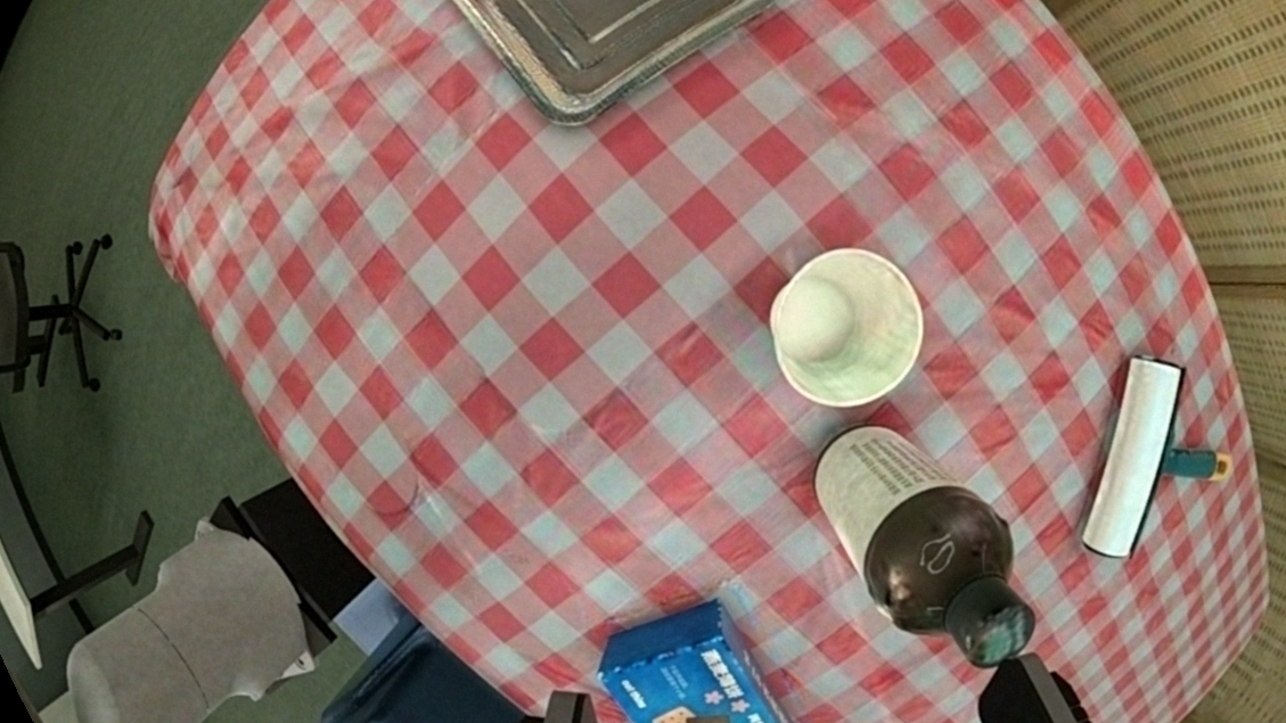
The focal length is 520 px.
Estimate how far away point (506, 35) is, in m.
0.282
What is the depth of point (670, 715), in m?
0.303
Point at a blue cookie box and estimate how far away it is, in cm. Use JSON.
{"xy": [711, 707], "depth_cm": 30.2}
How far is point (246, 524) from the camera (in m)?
0.342
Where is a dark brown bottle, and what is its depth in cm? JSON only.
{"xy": [918, 524], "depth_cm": 18.2}
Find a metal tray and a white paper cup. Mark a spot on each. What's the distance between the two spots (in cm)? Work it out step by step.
Metal tray: pixel (612, 40), depth: about 29.0 cm
White paper cup: pixel (859, 295), depth: about 29.2 cm
Difference in the image plane: about 22.6 cm
Depth difference = 29.2 - 29.0 = 0.2 cm
Straight-line distance = sqrt(difference in the image plane^2 + depth difference^2) = sqrt(22.6^2 + 0.2^2) = 22.6 cm
